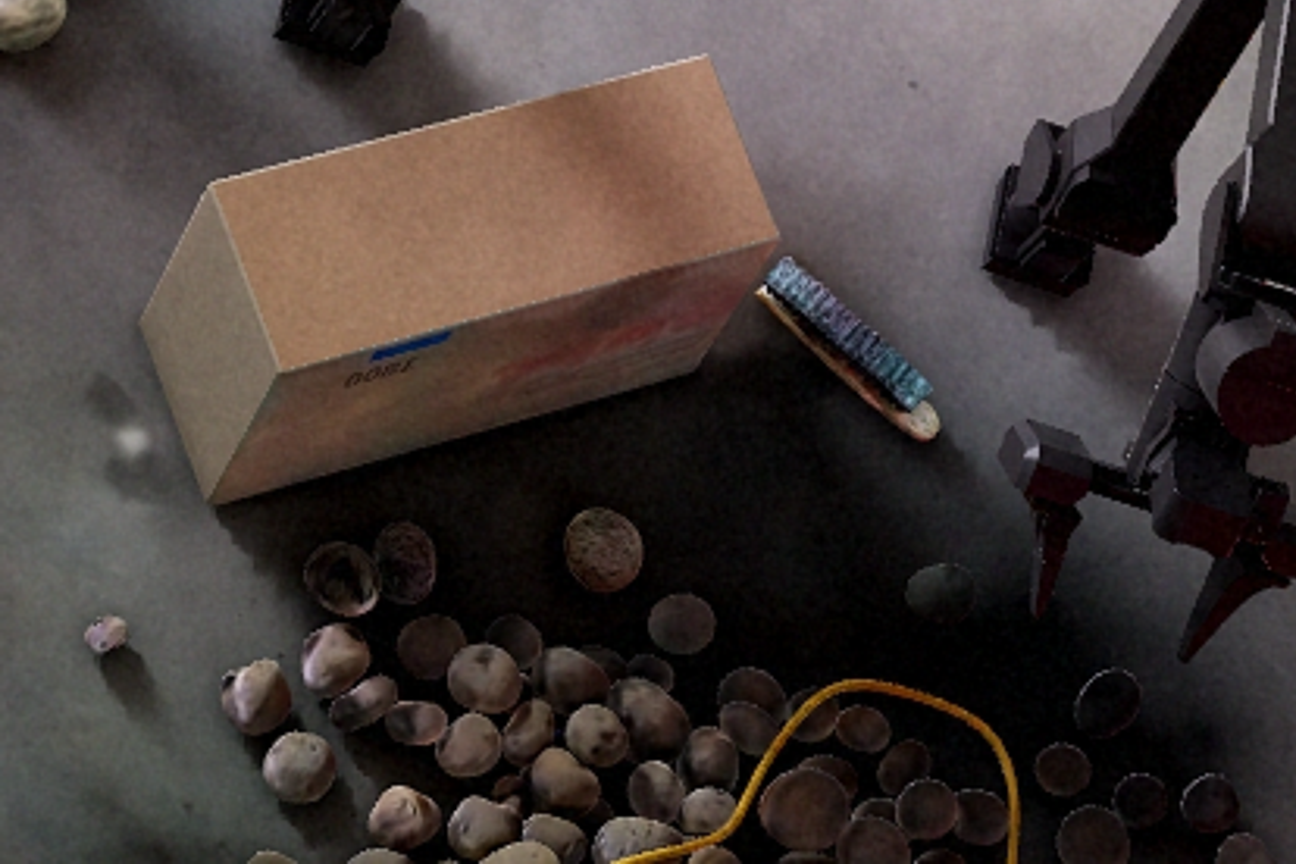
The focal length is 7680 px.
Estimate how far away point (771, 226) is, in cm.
445.8
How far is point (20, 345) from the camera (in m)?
4.45
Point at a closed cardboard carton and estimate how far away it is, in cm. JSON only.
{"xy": [530, 252], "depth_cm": 439.5}
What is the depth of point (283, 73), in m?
4.58
